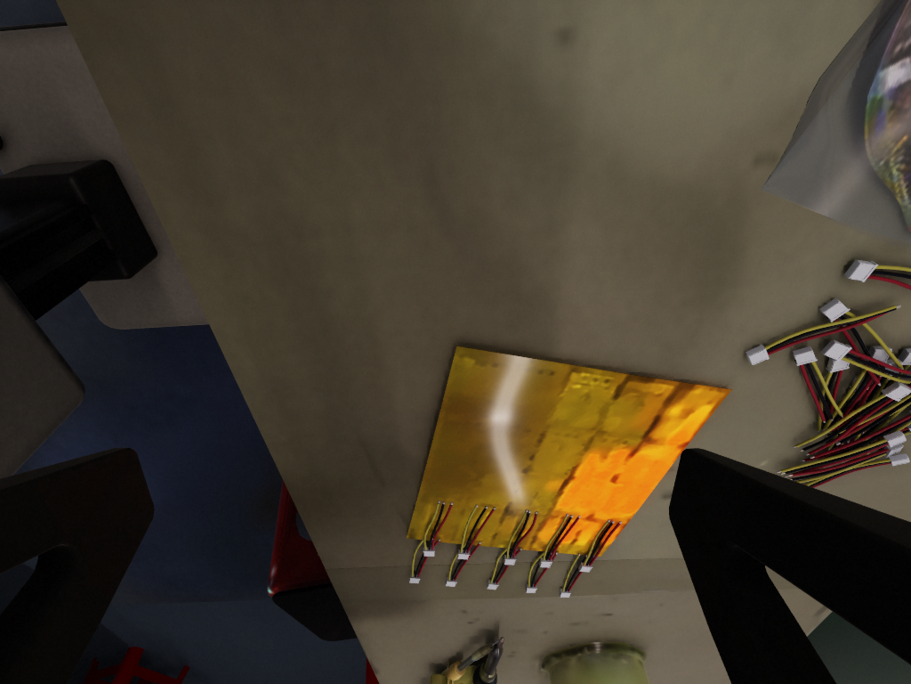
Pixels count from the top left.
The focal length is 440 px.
1. wrist camera vertical offset from the gripper's centerline to the spot at (584, 185)
Up 0.043 metres.
2. How far must I push the gripper forward so the fingertips line up with the wired plug near (874, 446)?
0.107 metres.
3. How far to the side of the end effector does the spot at (584, 185) lie?
Right 0.048 metres.
4. Is the gripper to the left of the wired plug near (874, 446) in the image? Write 1 for yes and 0 for no.
1
5. How far does the yellow rectangular panel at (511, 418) sit to either side of the jaws?
Right 0.033 metres.
6. How far does the spot at (880, 394) sit from the gripper fingertips?
0.220 metres.
7. Along the approach direction, how far must the gripper still advance to reach the spot at (584, 185)?
0.085 metres.
